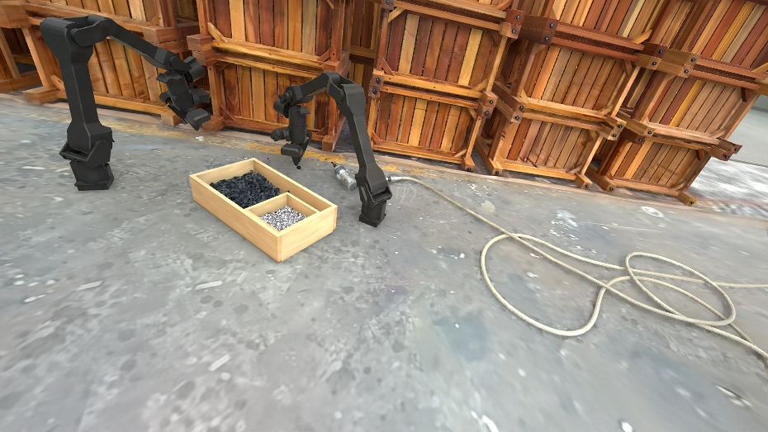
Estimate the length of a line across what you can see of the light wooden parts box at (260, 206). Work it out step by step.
Actual size ≈ 38.7 cm
Opposite edges: (200, 172), (317, 240)
Size in the image = sqrt((317 - 200)^2 + (240 - 172)^2) = 135 px
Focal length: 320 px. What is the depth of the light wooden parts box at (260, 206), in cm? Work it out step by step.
Depth = focal length * actual size / size in the image = 320 * 38.7 / 135 = 91.7 cm
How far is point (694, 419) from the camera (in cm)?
65.6
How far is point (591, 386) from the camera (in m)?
0.674
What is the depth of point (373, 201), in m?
0.920
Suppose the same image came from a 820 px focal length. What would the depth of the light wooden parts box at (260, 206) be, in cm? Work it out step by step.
Depth = focal length * actual size / size in the image = 820 * 38.7 / 135 = 235.1 cm
